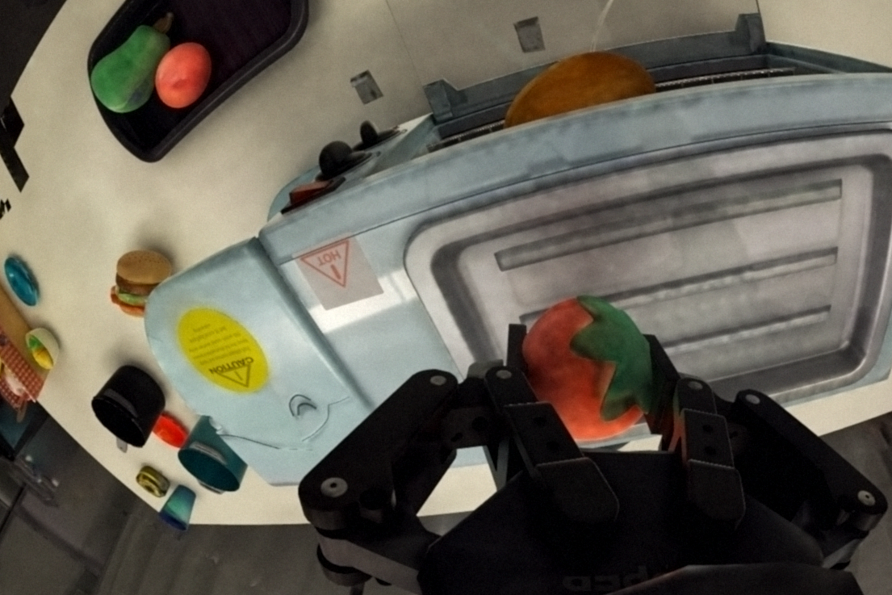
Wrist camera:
measured fingertip distance to the green pear @ 113,83: 423 mm
the red toy @ 190,71 offset left or right of the jaws: Left by 286 mm
Camera frame vertical offset sign from the gripper's centerline for the red toy @ 190,71: Up
the red toy @ 190,71 ahead of fingertips along the gripper's axis: 155 mm
